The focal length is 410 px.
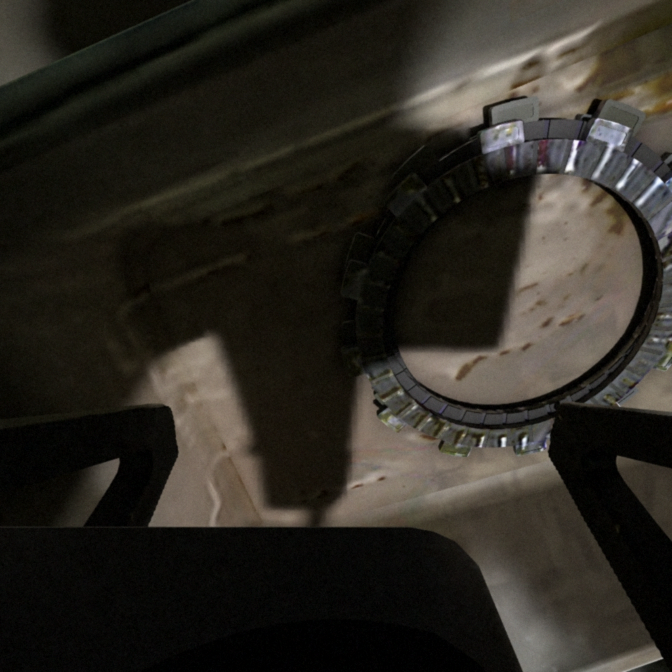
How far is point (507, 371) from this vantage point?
15.7 cm

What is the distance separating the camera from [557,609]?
0.472 feet

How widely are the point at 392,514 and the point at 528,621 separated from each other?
63mm

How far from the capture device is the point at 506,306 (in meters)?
0.145

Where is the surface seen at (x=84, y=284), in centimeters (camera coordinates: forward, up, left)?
(12.0, 1.5, 7.4)

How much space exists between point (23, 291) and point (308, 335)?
0.272ft

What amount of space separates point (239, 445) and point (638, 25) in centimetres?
18.6

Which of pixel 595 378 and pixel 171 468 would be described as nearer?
pixel 171 468

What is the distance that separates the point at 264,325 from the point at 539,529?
0.135 m

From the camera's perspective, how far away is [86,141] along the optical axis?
0.064 m

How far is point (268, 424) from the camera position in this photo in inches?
6.54

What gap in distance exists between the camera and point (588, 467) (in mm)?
85

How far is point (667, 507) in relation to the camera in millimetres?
154

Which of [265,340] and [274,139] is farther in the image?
[265,340]

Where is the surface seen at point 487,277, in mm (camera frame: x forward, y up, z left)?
(140, 20, -52)

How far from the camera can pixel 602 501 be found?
3.15 inches

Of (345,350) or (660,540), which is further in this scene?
(345,350)
